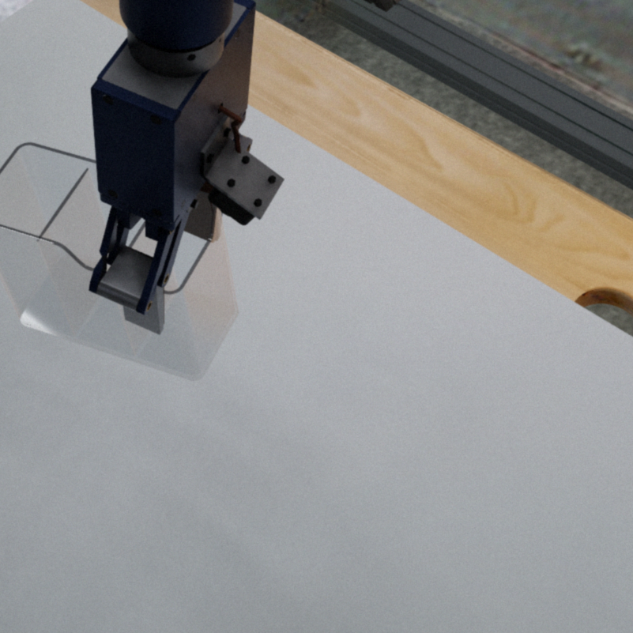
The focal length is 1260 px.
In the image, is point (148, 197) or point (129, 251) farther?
point (129, 251)

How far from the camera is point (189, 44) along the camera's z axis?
0.522 meters

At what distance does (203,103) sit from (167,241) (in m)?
0.081

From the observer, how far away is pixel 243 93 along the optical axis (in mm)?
614

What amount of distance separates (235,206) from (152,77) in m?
0.091

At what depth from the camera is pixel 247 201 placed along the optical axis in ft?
1.989

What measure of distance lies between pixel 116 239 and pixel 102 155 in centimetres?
7.0

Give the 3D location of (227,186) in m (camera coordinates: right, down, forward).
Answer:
(-0.043, -0.062, 0.604)

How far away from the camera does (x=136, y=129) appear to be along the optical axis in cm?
54.5

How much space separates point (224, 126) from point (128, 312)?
0.136 metres

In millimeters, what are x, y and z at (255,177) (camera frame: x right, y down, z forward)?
(-30, -68, 613)

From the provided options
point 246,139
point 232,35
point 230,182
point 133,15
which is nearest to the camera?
point 133,15

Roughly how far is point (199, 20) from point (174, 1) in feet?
0.052

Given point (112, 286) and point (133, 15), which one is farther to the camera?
point (112, 286)

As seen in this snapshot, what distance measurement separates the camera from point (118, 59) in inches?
21.42

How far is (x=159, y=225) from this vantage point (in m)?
0.598

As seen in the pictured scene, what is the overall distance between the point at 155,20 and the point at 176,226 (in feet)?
0.387

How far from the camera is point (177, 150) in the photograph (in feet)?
1.806

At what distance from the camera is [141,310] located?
0.625 metres

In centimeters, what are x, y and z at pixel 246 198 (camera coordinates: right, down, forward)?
(-3.3, -5.7, 60.7)

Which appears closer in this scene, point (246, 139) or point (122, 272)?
point (122, 272)

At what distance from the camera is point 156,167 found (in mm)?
561

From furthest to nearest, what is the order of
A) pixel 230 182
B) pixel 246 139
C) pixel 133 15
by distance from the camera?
pixel 246 139, pixel 230 182, pixel 133 15
